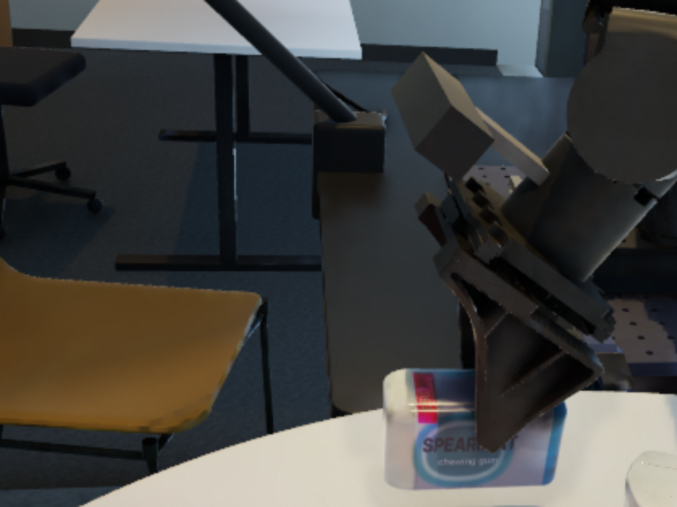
I want to know how far pixel (412, 357) is from the camera. (Unit: inches) A rough figure will do. Tell me briefly.
Answer: That's 35 inches.
Which is closer to the camera if you compare pixel (622, 443) and pixel (417, 170)? Tell me briefly.
Answer: Pixel (622, 443) is closest.
How far from pixel (622, 443) is pixel (504, 378), in inches? A rough figure will do. Tell me briefly.
Answer: approx 7 inches
In this picture, how far from the camera is pixel (419, 464), in inches? A rough figure will do. Tell me briefly.
Answer: It's about 23 inches away.
How far away from the viewer does pixel (491, 441) sit, in inches? A rough figure will do. Tell me briefly.
Answer: Estimated at 23 inches.
camera to pixel (504, 378) distance pls
(Unit: inches) A rough figure will do. Tell me briefly.
Answer: The camera is 22 inches from pixel (504, 378).
How far is pixel (419, 464) away from pixel (412, 357), in inches? A rough figure will do. Tell me briefly.
Answer: Close to 12 inches.
what depth is pixel (409, 438) at
(Unit: inches) A rough figure will do. Tell me briefly.
Answer: It's roughly 23 inches from the lens.
